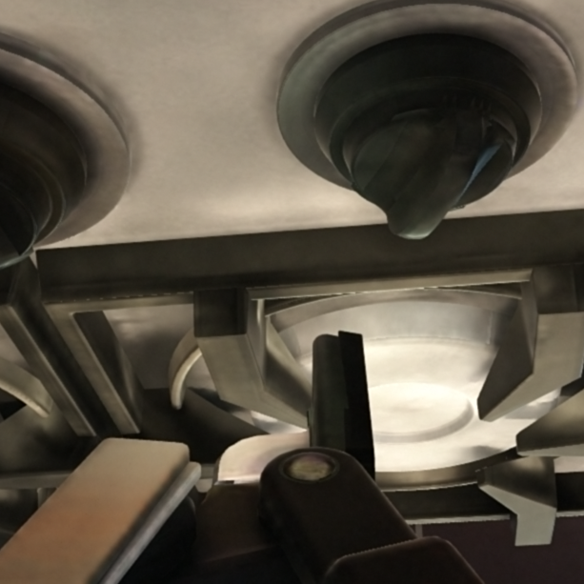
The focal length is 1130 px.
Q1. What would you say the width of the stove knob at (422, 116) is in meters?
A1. 0.032 m.

